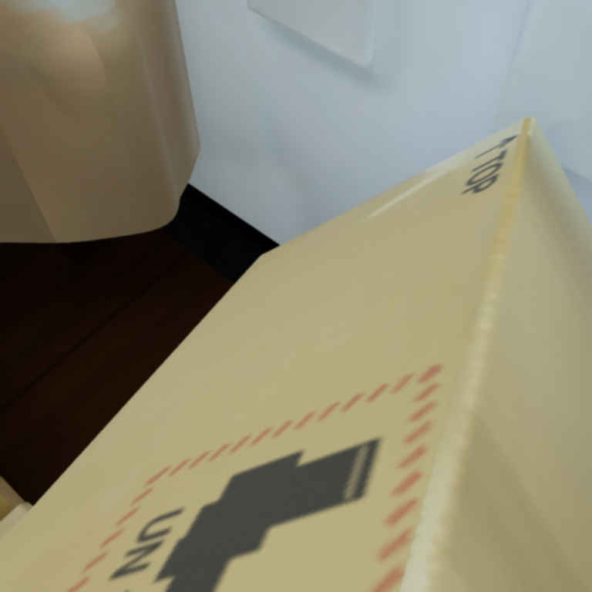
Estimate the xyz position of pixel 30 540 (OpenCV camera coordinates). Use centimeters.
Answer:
(-7.5, 6.9, 19.6)

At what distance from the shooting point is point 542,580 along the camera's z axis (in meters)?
0.12

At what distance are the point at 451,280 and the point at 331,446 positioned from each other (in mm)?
64

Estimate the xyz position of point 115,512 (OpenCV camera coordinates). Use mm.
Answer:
(-47, 56, 178)

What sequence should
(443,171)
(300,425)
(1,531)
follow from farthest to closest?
(1,531)
(443,171)
(300,425)

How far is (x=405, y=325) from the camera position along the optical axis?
0.17m

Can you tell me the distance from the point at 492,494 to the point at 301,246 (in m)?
0.23

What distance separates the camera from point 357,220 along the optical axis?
1.031 ft

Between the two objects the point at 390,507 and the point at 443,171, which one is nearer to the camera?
the point at 390,507

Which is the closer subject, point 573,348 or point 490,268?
point 490,268

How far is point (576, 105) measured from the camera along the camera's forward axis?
0.30 meters

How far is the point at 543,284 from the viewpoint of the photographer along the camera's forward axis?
0.661ft

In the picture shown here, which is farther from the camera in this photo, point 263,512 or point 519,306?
point 519,306

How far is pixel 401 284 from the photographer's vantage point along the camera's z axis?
0.669 feet

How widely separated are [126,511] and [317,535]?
75 millimetres

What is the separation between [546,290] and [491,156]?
90 mm

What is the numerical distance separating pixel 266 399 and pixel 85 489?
6.6 cm

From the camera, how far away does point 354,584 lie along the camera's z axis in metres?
0.10

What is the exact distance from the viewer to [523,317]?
17.4 cm

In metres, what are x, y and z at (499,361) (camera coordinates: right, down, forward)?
(0.043, 0.014, 0.147)

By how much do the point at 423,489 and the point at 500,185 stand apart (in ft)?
0.48

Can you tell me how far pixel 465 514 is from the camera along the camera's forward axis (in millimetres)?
109

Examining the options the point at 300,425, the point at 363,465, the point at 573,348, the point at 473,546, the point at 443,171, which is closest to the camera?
the point at 473,546
